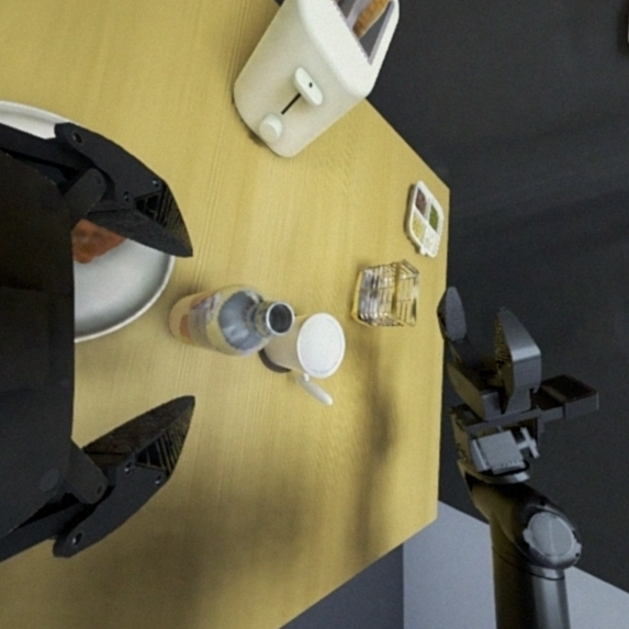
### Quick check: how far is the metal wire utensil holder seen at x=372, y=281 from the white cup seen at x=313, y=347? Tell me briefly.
Around 301 mm, point to point.

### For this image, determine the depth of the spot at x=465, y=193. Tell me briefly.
The depth is 1065 mm.

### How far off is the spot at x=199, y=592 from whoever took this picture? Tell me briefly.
I'd estimate 324 mm.

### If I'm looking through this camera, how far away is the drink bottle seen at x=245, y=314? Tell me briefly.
Roughly 198 mm.

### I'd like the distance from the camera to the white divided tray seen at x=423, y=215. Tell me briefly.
Depth: 732 mm.

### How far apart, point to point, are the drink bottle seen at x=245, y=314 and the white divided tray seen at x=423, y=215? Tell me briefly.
Best guess: 686 mm.

